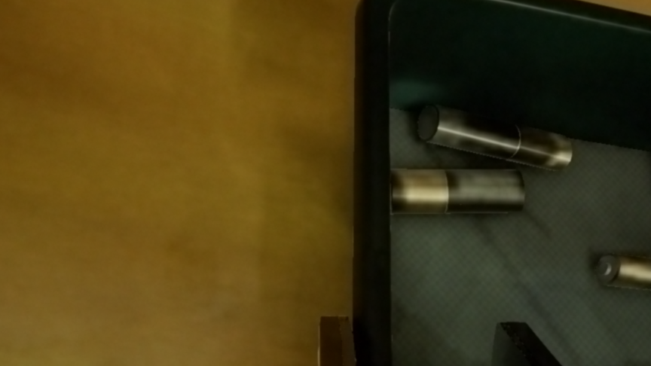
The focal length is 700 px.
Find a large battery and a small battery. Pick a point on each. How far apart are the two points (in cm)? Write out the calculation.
Large battery: at (503, 183), depth ≈ 22.4 cm
Small battery: at (632, 265), depth ≈ 23.3 cm
Difference in the image plane ≈ 5.2 cm
Depth difference = 23.3 − 22.4 = 0.9 cm
Total distance = √(difference in the image plane² + depth difference²) = √(5.2² + 0.9²) = 5.3 cm
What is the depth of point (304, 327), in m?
0.21
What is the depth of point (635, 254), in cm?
24.7
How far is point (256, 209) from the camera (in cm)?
21.7
